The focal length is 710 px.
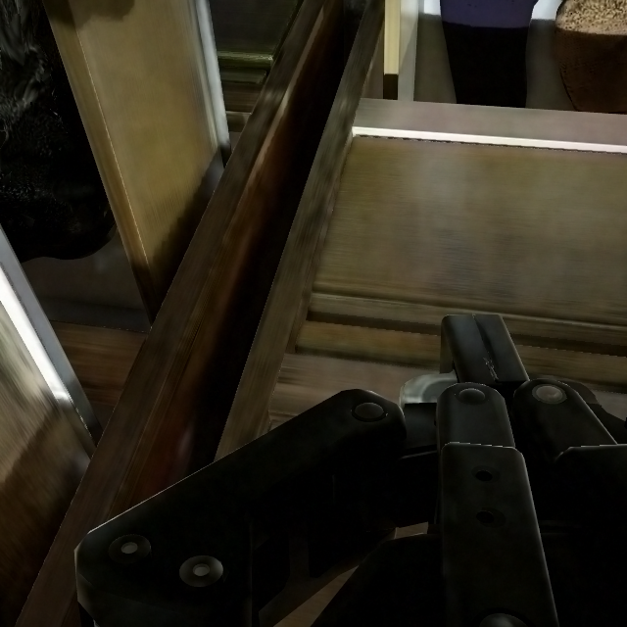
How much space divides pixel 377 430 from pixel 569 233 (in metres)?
0.36

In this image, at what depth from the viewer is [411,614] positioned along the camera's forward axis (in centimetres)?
8.3

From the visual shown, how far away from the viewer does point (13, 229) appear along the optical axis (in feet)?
1.69

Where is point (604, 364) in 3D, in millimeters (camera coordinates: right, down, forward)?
(153, 27, 373)

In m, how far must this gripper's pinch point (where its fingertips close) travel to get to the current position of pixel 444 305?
0.24

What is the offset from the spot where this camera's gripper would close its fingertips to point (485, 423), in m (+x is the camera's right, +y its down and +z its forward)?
(-0.009, 0.011, -0.054)

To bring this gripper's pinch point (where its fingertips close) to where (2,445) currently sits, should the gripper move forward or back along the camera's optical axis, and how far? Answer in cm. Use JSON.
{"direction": "forward", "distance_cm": 12.3}

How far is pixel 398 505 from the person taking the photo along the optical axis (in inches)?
4.81

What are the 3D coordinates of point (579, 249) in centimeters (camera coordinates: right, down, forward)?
(16.1, -3.9, 43.1)

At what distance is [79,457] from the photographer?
0.36 metres

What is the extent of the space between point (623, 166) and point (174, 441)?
344mm

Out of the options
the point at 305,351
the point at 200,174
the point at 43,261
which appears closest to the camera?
the point at 305,351

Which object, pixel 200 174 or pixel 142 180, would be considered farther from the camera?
pixel 200 174

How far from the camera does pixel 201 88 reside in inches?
18.43

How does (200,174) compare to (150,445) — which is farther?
(200,174)

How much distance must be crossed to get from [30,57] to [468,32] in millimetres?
413

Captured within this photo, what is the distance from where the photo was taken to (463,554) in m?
0.08

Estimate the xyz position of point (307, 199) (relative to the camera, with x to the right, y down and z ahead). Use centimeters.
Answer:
(-0.4, -7.6, 47.3)

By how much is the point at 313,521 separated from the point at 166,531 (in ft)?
0.13

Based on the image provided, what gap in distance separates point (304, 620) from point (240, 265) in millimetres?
261

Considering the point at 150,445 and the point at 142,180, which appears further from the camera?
the point at 142,180

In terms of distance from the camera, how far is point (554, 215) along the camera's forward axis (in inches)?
17.80

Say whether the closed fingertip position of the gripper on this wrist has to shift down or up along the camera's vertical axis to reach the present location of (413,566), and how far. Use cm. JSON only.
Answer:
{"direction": "down", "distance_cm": 2.5}

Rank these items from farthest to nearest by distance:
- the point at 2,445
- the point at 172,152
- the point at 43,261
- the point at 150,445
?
1. the point at 43,261
2. the point at 172,152
3. the point at 150,445
4. the point at 2,445

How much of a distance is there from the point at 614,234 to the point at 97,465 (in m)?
0.33

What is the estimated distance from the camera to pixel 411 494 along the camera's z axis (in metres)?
0.12

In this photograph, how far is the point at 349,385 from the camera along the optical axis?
371mm
